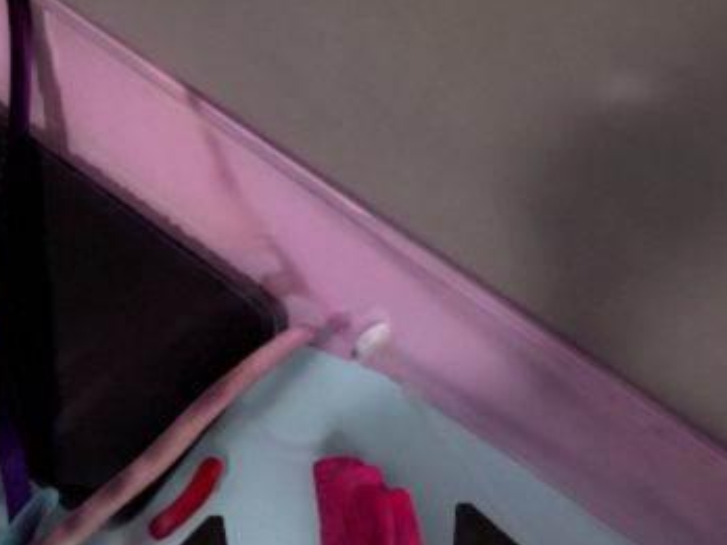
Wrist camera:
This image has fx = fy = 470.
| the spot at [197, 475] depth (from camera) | 14cm |
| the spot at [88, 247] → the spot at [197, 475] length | 8cm |
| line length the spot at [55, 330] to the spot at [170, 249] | 4cm |
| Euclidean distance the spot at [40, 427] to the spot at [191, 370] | 5cm |
